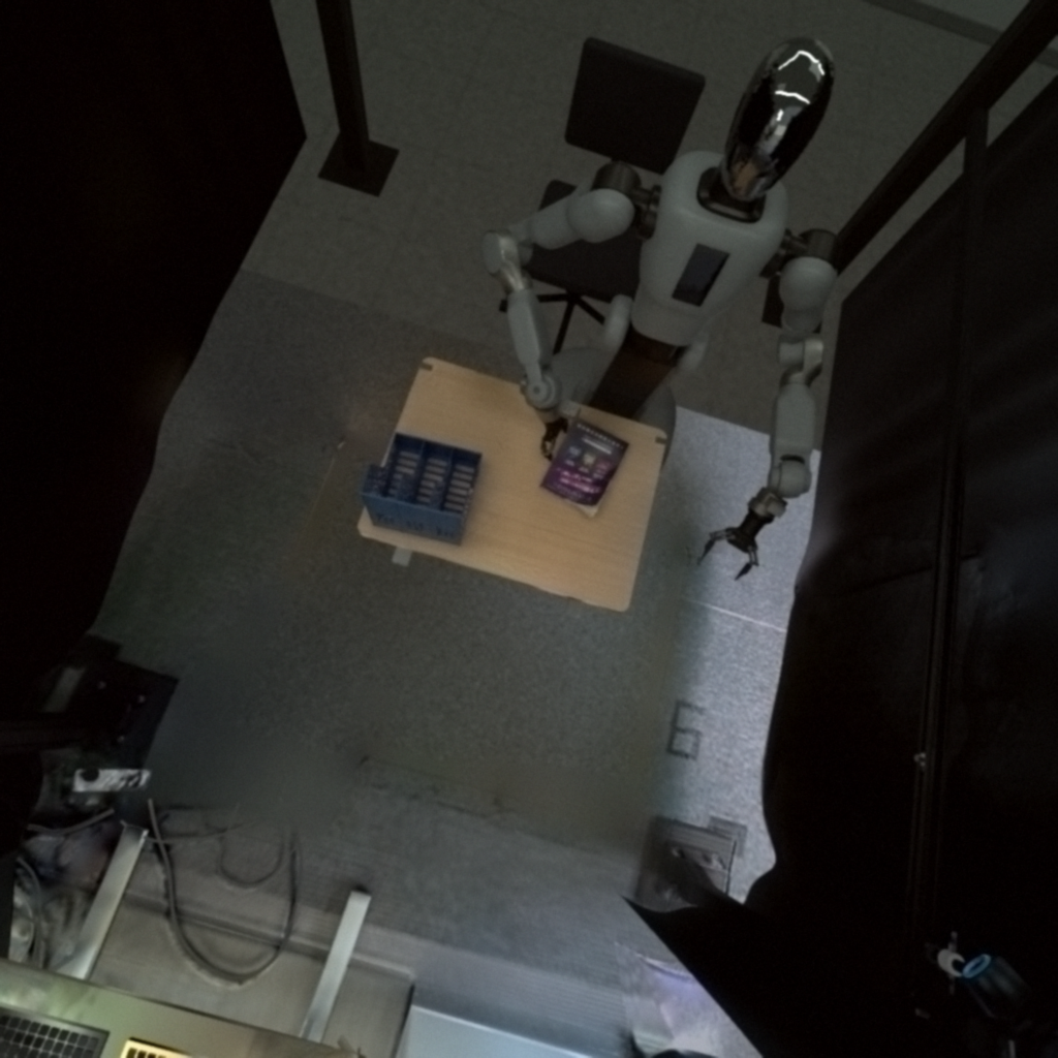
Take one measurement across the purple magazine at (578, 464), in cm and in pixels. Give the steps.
True size ~ 18.5 cm
Endpoints: (556, 452), (611, 481)
Size in pixels = sqrt((611 - 556)**2 + (481 - 452)**2) = 62 px
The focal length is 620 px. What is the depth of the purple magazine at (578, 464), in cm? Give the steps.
Distance = focal length * true size / size in pixels = 620 * 18.5 / 62 = 185.0 cm
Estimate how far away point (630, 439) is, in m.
1.910
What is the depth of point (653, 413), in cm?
229.7
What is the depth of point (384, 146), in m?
2.802
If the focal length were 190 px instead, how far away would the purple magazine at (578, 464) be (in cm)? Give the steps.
Distance = focal length * true size / size in pixels = 190 * 18.5 / 62 = 56.7 cm
